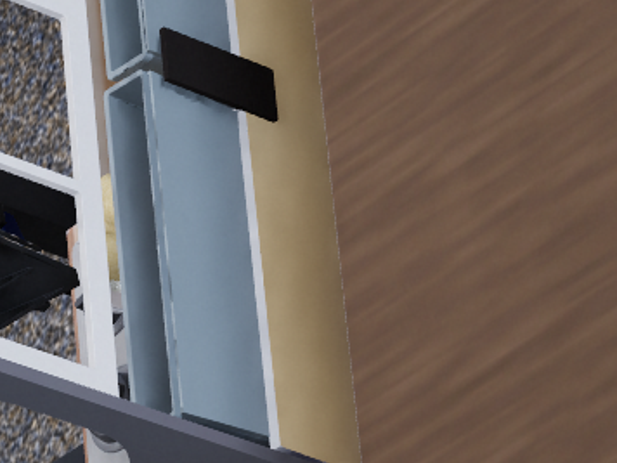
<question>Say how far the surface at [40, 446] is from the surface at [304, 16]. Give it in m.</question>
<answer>1.14 meters</answer>
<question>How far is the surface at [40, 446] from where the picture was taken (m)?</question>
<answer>4.69 meters</answer>
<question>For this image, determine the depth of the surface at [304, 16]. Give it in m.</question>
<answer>3.62 meters</answer>
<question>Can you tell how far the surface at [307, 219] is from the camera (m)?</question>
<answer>3.53 meters</answer>
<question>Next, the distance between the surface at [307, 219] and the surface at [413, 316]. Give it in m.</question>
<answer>0.27 meters</answer>
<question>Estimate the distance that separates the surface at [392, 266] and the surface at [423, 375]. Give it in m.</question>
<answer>0.08 meters</answer>
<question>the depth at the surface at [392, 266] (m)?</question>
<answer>3.30 meters</answer>
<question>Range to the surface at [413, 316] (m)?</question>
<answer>3.27 meters</answer>
